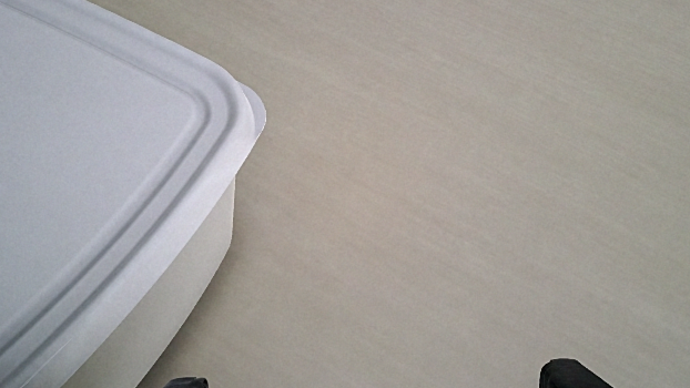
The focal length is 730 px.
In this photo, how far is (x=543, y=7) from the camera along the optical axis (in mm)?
368

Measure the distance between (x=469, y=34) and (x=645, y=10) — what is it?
103 millimetres

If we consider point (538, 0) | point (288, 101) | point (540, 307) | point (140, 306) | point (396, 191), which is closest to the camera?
point (140, 306)

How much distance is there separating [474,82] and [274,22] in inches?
3.70

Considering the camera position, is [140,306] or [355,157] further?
[355,157]

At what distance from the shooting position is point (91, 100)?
0.675ft

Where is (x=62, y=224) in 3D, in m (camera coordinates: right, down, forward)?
(-0.069, 0.007, 0.179)

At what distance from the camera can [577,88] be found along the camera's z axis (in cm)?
33.2

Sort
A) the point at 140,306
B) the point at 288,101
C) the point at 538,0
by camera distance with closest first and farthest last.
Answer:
the point at 140,306, the point at 288,101, the point at 538,0

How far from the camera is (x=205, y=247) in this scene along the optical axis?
0.719ft

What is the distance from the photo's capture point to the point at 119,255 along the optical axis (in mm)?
175

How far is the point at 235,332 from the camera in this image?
0.766 feet

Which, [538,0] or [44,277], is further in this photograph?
[538,0]

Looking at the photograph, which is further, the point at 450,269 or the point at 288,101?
the point at 288,101

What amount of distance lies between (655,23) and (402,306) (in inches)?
8.84

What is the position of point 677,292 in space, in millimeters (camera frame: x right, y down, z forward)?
(122, 36, 266)

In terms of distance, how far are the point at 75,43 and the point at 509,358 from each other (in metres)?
0.17

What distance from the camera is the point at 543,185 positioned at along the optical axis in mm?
291

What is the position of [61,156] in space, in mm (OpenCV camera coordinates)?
(-74, -10, 192)

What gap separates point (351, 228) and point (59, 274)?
11.7 cm

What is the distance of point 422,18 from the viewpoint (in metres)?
0.35

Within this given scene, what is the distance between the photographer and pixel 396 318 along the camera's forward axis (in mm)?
244

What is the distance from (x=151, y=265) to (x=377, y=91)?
0.16m
